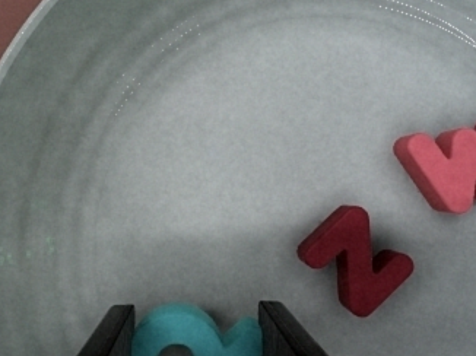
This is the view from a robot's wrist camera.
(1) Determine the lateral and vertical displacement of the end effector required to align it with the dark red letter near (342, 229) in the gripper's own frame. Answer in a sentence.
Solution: It's 4.1 cm to the right and 2.9 cm up in the gripper's frame.
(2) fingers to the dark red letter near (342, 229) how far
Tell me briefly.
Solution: Something like 5.0 cm.
